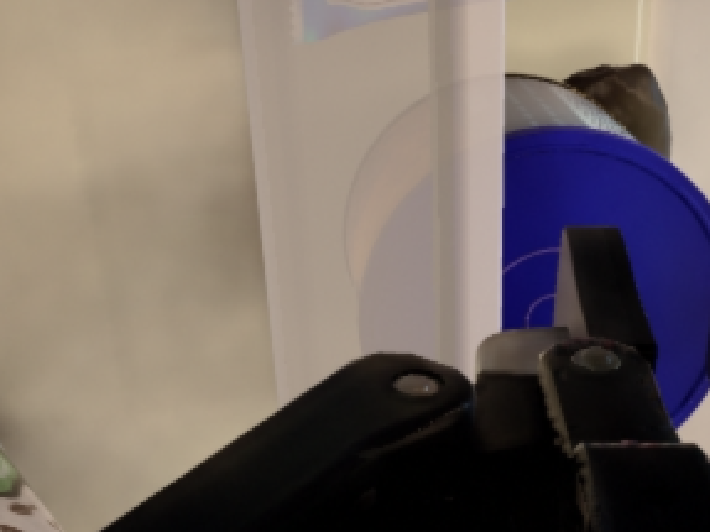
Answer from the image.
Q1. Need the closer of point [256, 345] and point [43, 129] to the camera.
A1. point [43, 129]

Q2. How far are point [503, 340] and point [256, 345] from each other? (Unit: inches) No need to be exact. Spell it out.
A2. nine inches

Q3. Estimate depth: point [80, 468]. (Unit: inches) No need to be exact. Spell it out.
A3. fourteen inches

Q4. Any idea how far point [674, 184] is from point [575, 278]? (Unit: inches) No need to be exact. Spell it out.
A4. five inches

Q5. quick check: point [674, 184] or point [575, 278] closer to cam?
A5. point [575, 278]

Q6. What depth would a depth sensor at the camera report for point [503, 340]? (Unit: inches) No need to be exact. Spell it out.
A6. six inches

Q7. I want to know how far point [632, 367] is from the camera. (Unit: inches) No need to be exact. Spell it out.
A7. five inches

